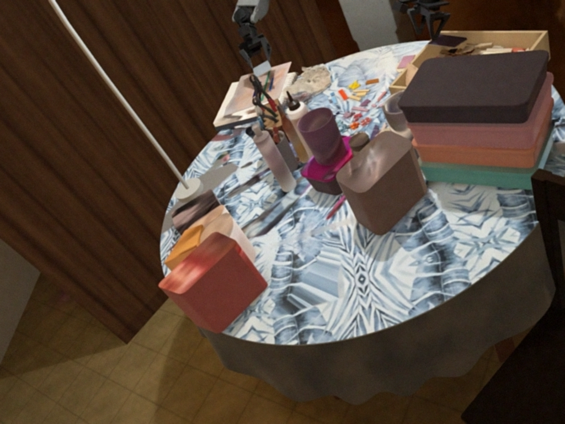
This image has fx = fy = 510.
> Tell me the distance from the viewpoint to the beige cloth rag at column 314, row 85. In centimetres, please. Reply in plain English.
Somewhere near 181 cm.
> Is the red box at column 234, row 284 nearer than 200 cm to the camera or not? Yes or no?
yes
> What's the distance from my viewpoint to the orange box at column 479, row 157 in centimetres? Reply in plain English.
It's roughly 114 cm from the lens.
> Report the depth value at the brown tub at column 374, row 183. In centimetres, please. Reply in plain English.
114 cm or so.
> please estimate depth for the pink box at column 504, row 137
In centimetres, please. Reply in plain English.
Depth: 106 cm.
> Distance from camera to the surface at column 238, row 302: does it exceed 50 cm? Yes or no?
yes
